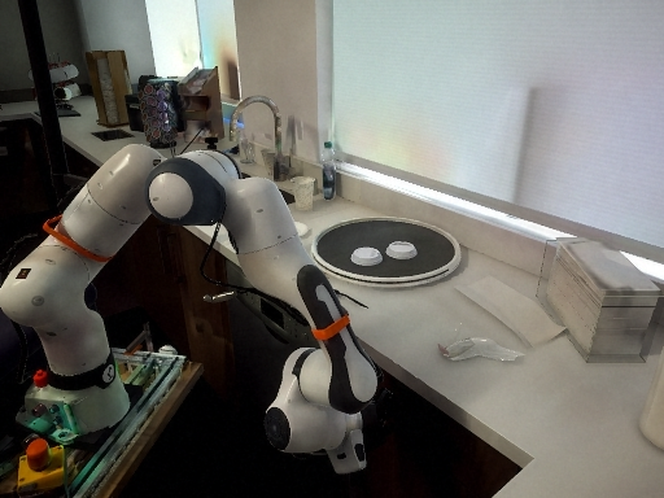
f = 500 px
(1) Now find how far the paper cup at 300,195 is from the white folded paper sheet at 484,293.
Solution: 0.81m
(2) I want to know how far the pale rectangular block at 623,275 is from the camera.
Solution: 1.07m
(3) What's the distance from my viewpoint to the bottle at 331,182?
Solution: 1.97m
(4) What distance is point 324,231 from the camera at?
Solution: 1.65m
(5) Which is closest to the camera between the round dark tray at 431,250 and the paper cup at 300,195?
Solution: the round dark tray
(6) Between the white folded paper sheet at 484,293 and point 528,426, what's closest to the camera?
Solution: point 528,426
